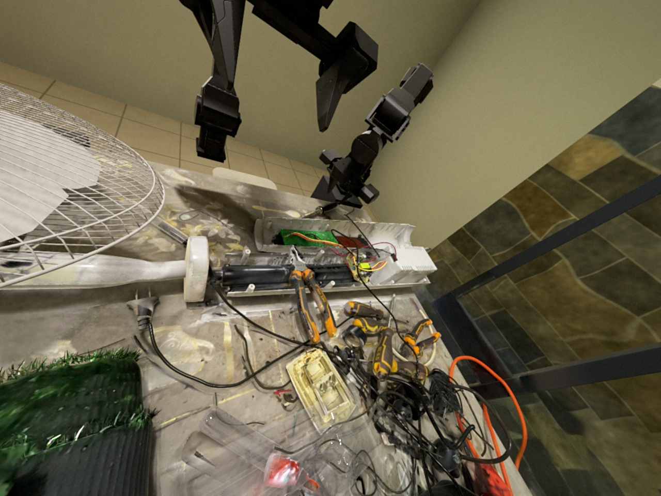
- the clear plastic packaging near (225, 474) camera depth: 20.1 cm
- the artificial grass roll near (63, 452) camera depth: 13.6 cm
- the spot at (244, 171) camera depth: 176.4 cm
